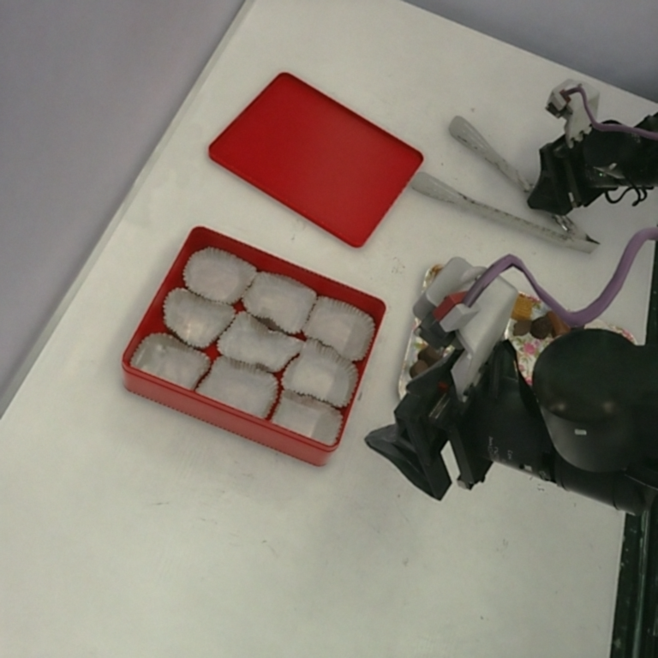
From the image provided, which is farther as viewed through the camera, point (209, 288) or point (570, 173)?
point (570, 173)

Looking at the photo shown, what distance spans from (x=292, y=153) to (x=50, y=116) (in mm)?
414

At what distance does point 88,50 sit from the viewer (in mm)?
664

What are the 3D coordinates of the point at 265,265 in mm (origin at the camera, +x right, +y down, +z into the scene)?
(-77, -77, 869)

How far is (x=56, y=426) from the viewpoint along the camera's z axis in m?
0.77

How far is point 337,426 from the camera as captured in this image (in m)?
0.82

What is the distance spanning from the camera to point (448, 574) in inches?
30.78

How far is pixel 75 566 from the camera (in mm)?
709

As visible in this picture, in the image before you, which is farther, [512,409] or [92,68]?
[92,68]

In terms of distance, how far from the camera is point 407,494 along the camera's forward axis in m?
0.81

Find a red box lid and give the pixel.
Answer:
(321, 167)

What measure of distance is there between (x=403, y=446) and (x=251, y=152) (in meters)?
0.59

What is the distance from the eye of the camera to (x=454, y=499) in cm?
82.2

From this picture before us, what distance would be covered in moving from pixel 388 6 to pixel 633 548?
0.90 m

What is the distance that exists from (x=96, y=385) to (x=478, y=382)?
0.48 metres

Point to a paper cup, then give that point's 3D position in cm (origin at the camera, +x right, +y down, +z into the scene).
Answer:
(324, 369), at (-0.6, 4.8, 86.0)

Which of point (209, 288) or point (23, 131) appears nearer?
point (23, 131)

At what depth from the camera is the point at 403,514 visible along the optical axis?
0.80 m

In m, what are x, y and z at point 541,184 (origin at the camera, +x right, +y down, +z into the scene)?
(0.294, -0.200, 1.001)
